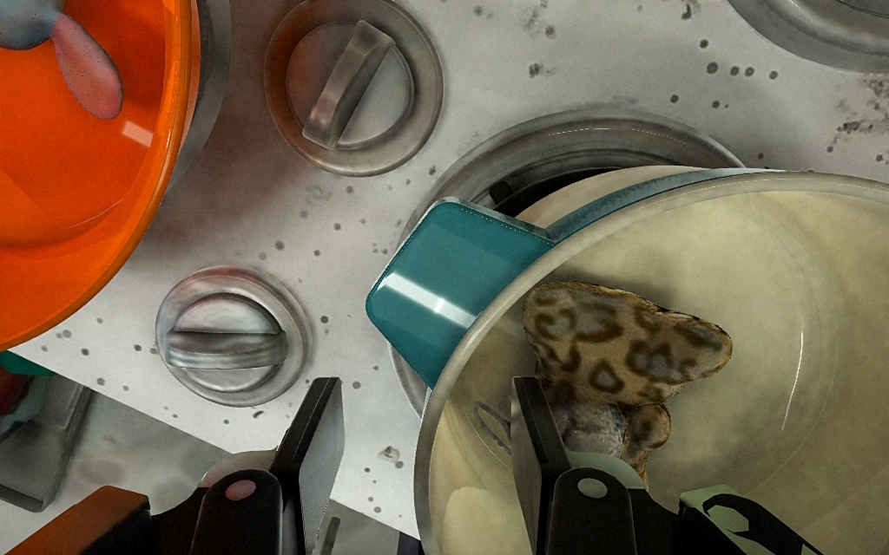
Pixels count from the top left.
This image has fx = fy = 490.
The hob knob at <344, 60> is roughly 3.6 cm across.
